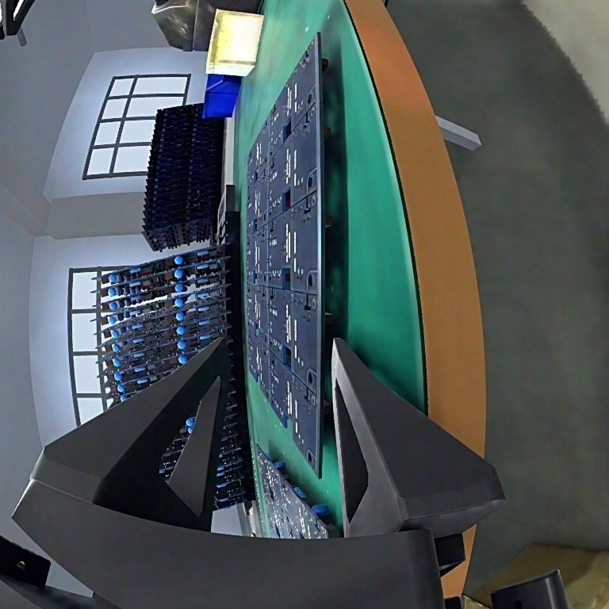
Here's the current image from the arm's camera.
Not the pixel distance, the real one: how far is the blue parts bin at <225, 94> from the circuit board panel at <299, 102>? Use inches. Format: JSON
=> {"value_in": 17.2}
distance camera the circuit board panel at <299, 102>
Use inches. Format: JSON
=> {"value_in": 4.8}
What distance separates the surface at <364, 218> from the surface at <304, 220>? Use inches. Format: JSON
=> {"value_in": 1.2}
